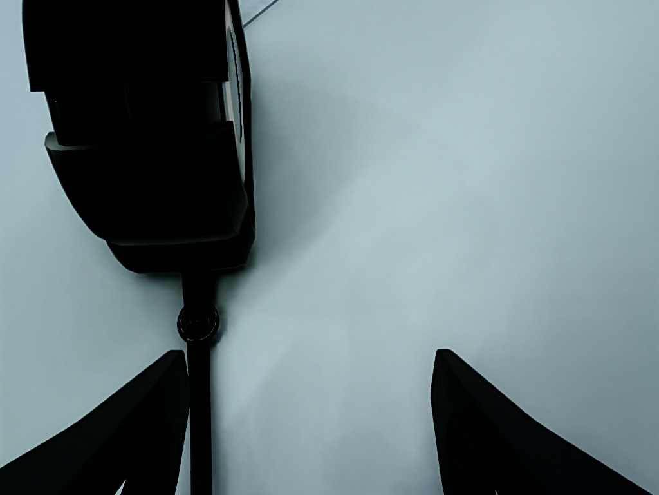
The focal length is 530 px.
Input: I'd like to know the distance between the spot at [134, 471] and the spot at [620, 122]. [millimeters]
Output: 201 millimetres.
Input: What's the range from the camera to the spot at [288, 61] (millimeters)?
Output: 215 millimetres.
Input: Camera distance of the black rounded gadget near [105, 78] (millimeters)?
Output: 107 millimetres.
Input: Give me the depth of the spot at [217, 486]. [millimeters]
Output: 140 millimetres.
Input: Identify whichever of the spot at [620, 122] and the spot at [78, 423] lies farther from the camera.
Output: The spot at [620, 122].
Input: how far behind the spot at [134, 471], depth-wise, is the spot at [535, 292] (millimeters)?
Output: 70 millimetres.
